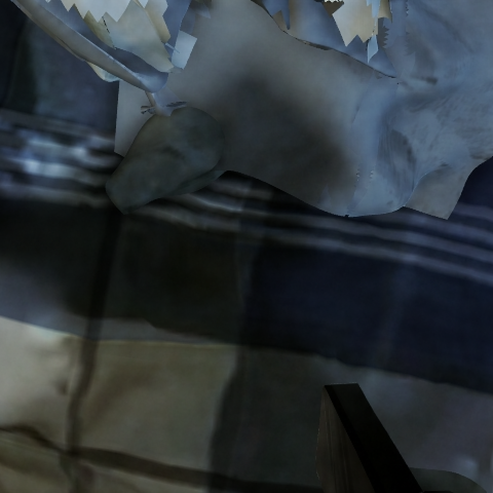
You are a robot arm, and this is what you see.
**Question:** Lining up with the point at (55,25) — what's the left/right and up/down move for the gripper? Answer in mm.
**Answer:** Left: 32 millimeters / up: 79 millimeters

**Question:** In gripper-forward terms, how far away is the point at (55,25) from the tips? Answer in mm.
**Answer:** 144 millimeters

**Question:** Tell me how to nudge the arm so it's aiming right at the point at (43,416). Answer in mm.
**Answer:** Left: 54 millimeters / down: 119 millimeters

